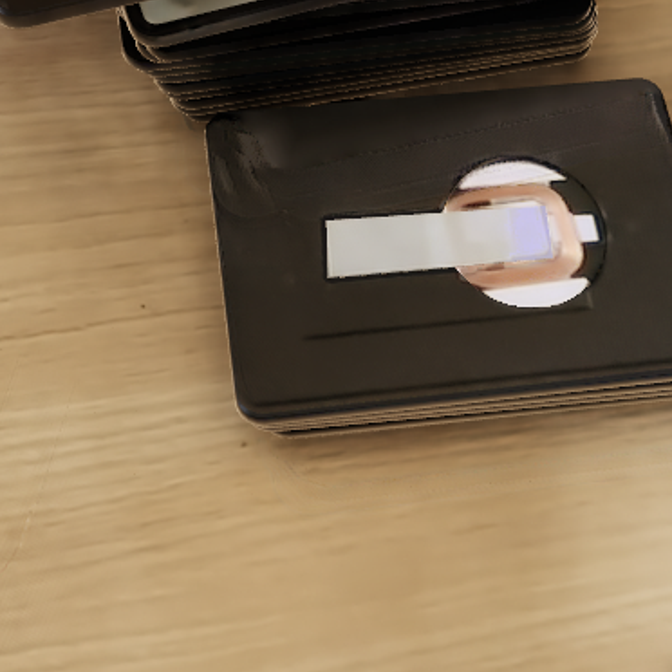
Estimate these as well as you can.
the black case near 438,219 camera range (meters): 0.382
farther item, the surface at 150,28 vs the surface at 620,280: surface at 620,280
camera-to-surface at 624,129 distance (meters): 0.400
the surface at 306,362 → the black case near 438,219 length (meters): 0.063
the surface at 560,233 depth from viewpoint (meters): 0.384
